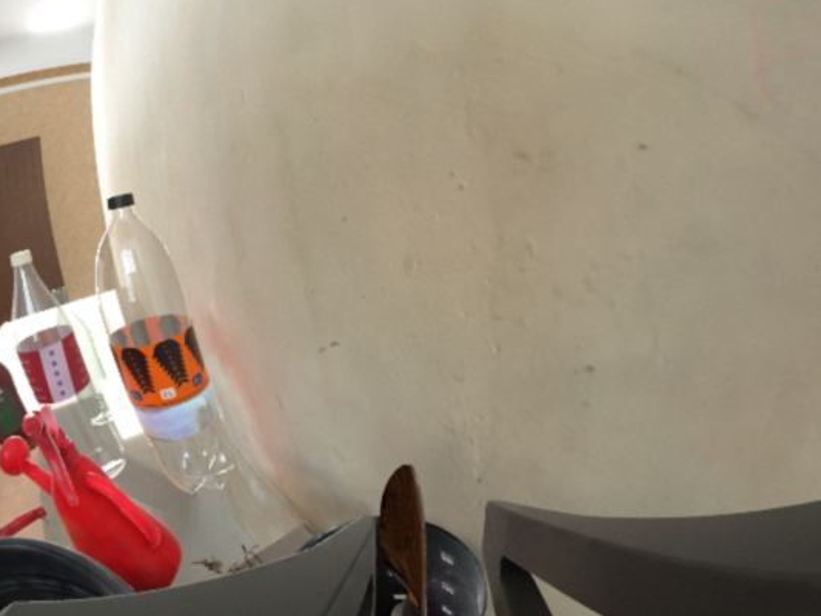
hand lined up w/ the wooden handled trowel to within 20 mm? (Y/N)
N
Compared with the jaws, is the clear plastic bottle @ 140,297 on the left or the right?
left
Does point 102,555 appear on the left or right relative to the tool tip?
left
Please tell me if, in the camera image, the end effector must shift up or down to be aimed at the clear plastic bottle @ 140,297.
up
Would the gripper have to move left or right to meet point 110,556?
left
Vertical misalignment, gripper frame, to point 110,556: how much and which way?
down: 193 mm
